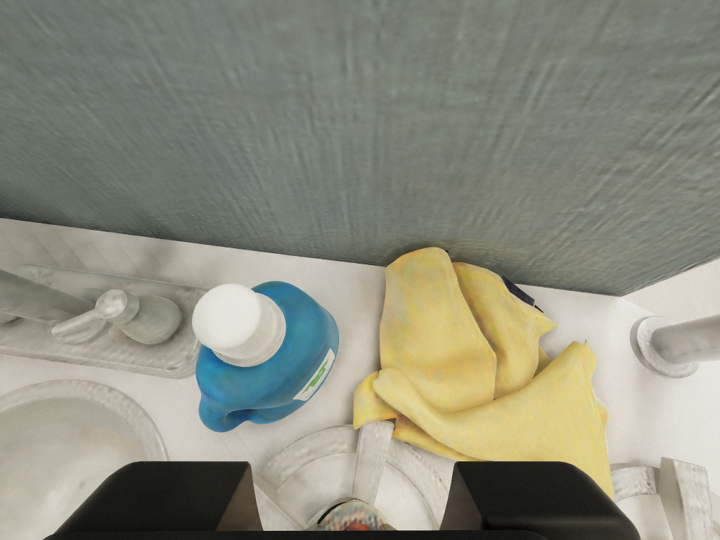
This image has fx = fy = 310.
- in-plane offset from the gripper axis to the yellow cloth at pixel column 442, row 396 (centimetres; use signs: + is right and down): [5.2, -3.2]
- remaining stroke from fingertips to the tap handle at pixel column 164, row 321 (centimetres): 6.5
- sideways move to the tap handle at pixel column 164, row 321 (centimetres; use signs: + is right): -10.8
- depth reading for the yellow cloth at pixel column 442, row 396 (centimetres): 17.2
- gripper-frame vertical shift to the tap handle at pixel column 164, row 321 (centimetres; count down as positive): -7.0
